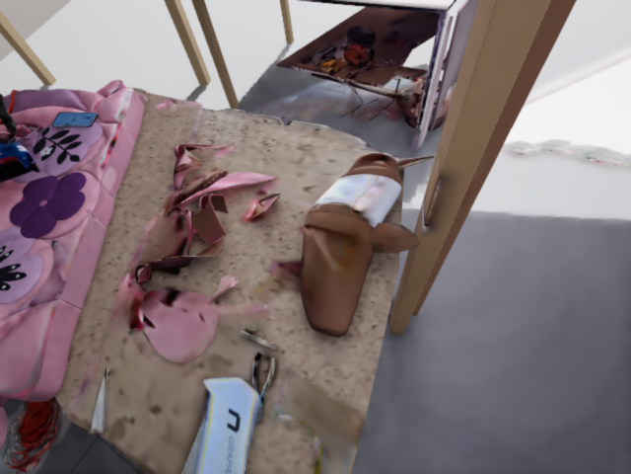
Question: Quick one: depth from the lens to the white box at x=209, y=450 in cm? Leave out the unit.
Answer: 68.8

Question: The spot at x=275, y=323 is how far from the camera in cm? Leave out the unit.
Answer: 86.6

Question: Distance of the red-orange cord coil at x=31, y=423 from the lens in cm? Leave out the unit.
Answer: 161.4

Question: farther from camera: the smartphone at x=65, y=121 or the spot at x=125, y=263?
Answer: smartphone at x=65, y=121

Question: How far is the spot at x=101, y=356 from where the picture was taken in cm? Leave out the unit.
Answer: 86.2

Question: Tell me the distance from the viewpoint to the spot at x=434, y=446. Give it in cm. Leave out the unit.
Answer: 147.8

